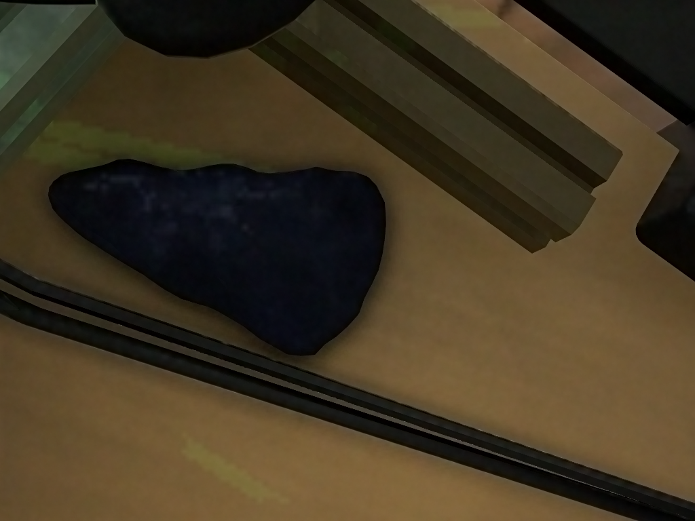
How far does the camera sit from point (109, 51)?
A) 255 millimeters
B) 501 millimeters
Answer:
A)
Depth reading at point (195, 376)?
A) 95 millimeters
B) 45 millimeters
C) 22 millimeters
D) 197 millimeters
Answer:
D)
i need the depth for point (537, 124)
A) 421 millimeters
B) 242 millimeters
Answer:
B)
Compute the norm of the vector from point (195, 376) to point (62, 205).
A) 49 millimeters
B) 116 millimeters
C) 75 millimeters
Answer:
C)
